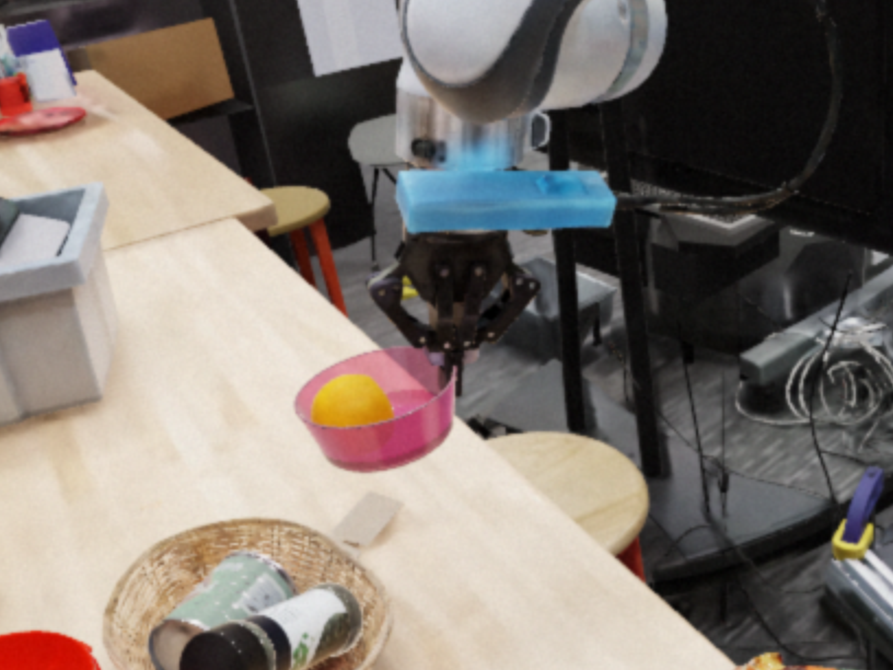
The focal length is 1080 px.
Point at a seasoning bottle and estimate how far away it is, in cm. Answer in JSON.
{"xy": [303, 642], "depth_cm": 66.9}
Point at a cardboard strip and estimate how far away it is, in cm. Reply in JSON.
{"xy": [373, 513], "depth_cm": 88.2}
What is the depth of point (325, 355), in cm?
117.9
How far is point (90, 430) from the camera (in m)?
1.08
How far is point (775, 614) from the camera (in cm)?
220.3
